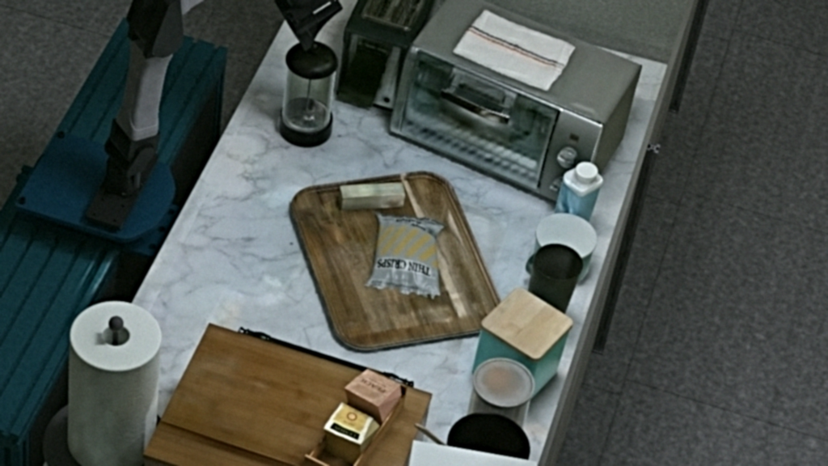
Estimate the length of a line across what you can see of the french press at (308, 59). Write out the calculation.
True size ≈ 9.7 cm
Edge pixels: (285, 59), (337, 59)
Size in pixels = 337 − 285 = 52 px
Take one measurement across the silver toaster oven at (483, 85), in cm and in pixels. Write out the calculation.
True size ≈ 44.5 cm
Edge pixels: (406, 54), (620, 142)
Size in pixels = √((620 − 406)² + (142 − 54)²) = 231 px
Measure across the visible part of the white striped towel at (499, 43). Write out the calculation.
True size ≈ 19.8 cm
Edge pixels: (465, 30), (562, 69)
Size in pixels = √((562 − 465)² + (69 − 30)²) = 105 px
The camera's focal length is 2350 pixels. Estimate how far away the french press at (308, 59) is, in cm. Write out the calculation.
Depth = focal length × true size / size in pixels = 2350 × 9.7 / 52 = 438.4 cm
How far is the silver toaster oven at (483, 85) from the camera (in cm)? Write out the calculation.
Depth = focal length × true size / size in pixels = 2350 × 44.5 / 231 = 452.7 cm
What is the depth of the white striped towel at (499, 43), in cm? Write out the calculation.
Depth = focal length × true size / size in pixels = 2350 × 19.8 / 105 = 443.1 cm
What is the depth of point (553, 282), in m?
4.079
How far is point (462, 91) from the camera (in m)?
4.357
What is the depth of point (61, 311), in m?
4.211
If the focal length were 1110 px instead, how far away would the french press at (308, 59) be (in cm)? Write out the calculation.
Depth = focal length × true size / size in pixels = 1110 × 9.7 / 52 = 207.1 cm
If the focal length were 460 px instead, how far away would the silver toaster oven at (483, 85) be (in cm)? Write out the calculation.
Depth = focal length × true size / size in pixels = 460 × 44.5 / 231 = 88.6 cm
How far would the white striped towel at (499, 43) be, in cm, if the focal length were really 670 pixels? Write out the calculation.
Depth = focal length × true size / size in pixels = 670 × 19.8 / 105 = 126.3 cm
